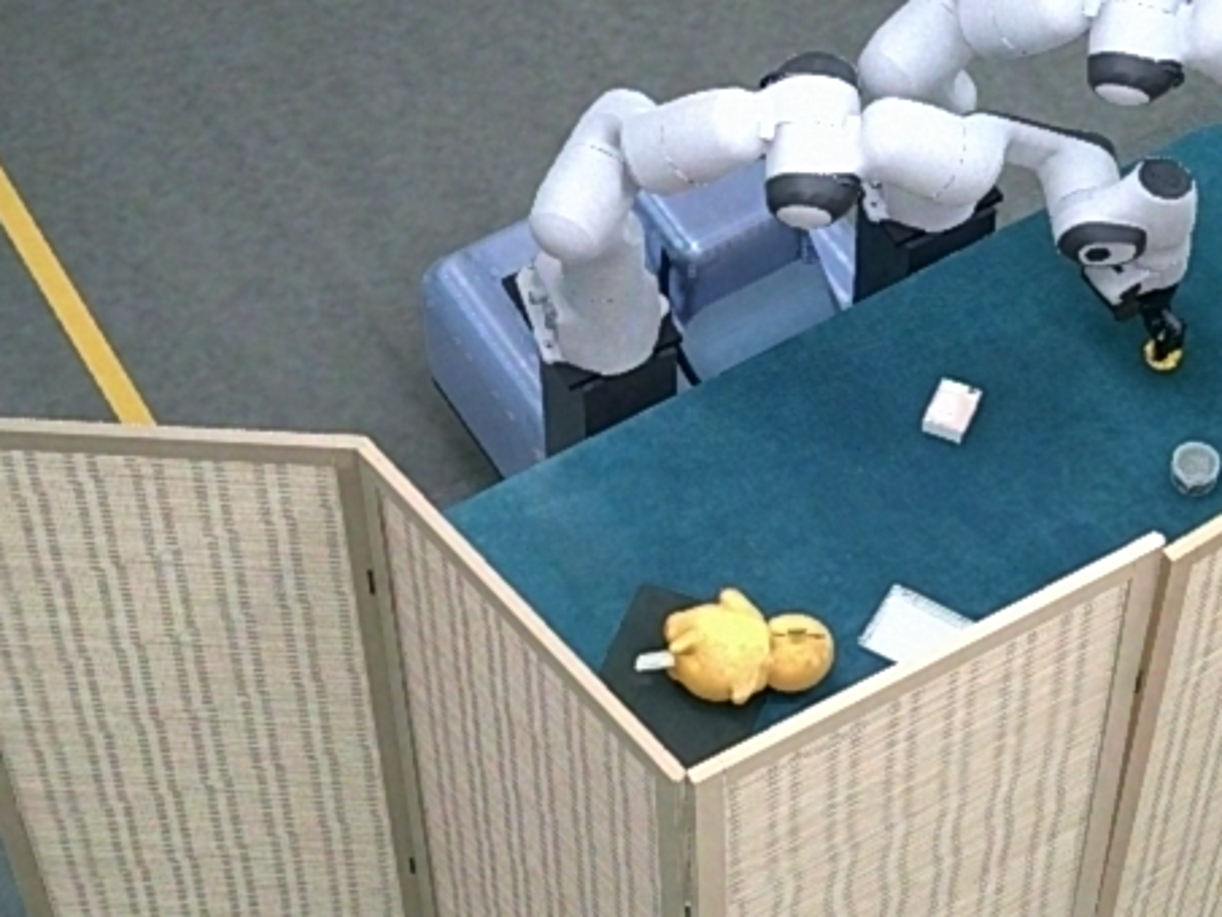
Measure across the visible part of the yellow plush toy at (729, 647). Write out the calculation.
Real span ≈ 19.9 cm
Opposite edges: (666, 625), (817, 679)
Span in pixels = √((817 - 666)² + (679 - 625)²) = 160 px
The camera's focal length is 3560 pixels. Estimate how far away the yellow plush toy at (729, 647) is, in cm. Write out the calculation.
Depth = focal length · real span / span in pixels = 3560 · 19.9 / 160 = 442.8 cm
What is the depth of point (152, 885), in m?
4.288
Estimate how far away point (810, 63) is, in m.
4.299
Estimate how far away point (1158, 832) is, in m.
3.963
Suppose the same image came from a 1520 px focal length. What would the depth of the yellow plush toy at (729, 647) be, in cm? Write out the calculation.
Depth = focal length · real span / span in pixels = 1520 · 19.9 / 160 = 189.0 cm
